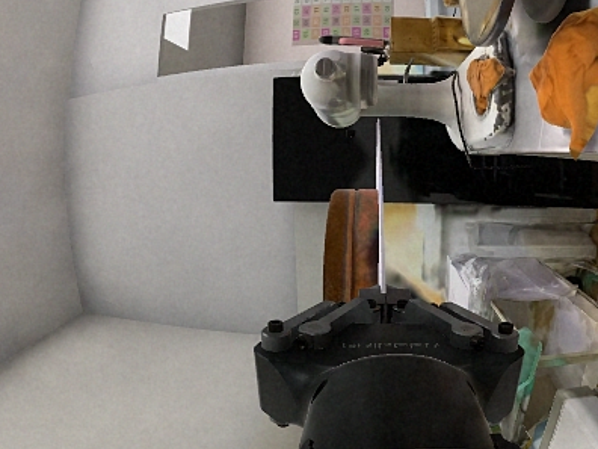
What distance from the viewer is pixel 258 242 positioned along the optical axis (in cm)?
168.0

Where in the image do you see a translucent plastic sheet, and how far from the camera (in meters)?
(539, 284), 1.113 meters

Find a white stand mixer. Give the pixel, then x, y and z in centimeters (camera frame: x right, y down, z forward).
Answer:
[322, 83], at (3.9, -26.3, 66.8)

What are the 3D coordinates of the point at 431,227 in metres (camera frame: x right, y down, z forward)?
(0.559, 0.013, 1.519)

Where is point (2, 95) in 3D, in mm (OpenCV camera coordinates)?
(-1443, -592, 1336)

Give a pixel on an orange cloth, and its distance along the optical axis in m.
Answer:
(570, 62), 0.316 m

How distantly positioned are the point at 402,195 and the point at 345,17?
0.831 meters

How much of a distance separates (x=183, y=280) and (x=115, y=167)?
0.674 m

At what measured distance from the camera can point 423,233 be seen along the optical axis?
1530 mm

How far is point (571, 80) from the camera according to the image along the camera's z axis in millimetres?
317

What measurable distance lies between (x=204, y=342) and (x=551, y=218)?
1709mm

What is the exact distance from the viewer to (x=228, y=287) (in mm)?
1753

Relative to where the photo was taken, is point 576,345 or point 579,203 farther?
point 579,203

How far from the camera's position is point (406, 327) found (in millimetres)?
134

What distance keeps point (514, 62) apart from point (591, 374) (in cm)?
93.8

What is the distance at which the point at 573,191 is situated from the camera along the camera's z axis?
111.6 cm

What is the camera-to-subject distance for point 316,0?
4.753 feet

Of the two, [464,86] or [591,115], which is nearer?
[591,115]

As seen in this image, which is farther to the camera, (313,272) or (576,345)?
(313,272)

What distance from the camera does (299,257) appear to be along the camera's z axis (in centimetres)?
165.5
